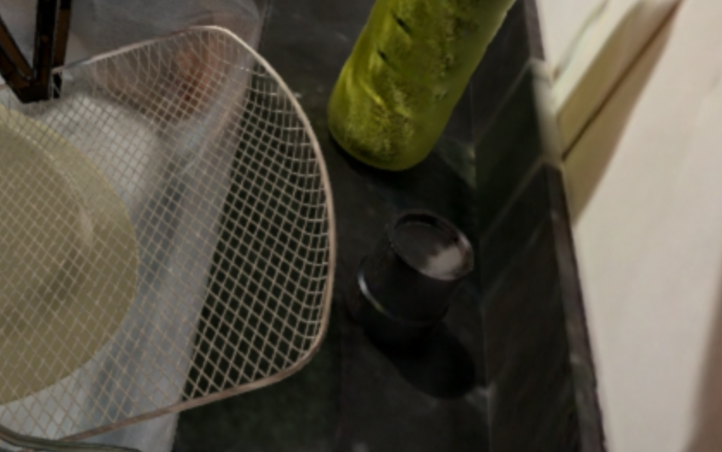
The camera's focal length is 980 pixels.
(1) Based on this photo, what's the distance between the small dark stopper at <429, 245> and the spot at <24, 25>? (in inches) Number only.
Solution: 14.3
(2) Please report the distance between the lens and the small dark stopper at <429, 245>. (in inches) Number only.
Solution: 16.0
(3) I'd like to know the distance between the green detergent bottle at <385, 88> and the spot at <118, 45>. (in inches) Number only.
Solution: 10.2
